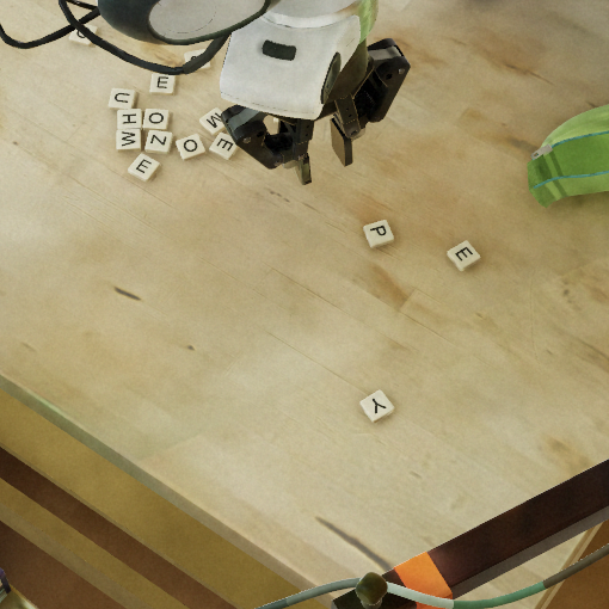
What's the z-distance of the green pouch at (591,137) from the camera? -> 1.35 m.
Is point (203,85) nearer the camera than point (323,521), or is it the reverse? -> Point (323,521).
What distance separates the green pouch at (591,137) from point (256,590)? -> 0.69 m.
